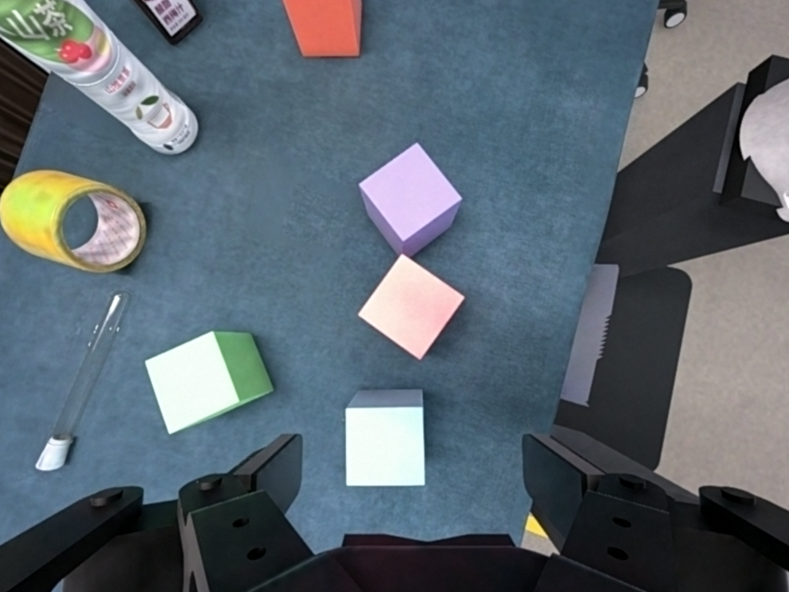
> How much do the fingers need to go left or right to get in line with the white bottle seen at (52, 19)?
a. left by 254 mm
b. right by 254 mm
a
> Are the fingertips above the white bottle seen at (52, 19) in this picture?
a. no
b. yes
a
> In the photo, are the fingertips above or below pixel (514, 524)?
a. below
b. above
b
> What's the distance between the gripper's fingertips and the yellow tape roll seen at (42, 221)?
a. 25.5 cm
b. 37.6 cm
b
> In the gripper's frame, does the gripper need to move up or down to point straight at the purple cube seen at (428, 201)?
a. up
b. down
a
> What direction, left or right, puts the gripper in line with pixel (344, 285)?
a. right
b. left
b
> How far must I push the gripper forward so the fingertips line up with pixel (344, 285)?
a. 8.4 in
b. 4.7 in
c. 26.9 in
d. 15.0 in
a
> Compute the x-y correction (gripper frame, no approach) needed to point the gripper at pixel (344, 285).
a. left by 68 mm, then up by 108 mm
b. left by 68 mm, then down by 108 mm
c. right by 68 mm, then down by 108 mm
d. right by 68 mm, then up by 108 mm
a
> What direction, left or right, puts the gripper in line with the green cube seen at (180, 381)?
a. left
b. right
a
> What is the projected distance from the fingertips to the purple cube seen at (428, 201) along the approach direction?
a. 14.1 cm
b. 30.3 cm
a
